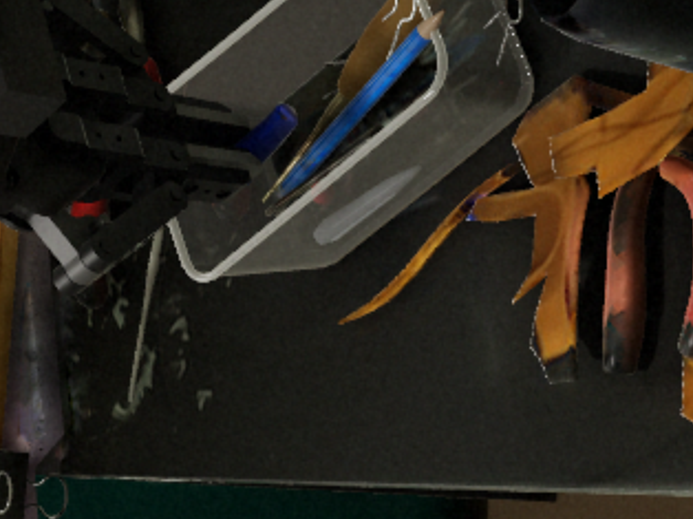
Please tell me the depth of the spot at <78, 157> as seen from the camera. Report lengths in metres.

1.61 meters from the camera.

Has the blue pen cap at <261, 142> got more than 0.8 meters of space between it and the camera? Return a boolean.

true

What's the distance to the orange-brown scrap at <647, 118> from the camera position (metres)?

1.56 meters, roughly.

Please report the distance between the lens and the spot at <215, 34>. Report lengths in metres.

1.78 meters.

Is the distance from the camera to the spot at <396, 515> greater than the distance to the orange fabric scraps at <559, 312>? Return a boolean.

true

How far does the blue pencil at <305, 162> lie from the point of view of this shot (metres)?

Estimated at 1.69 meters.

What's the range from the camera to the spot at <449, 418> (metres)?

Around 1.66 meters.

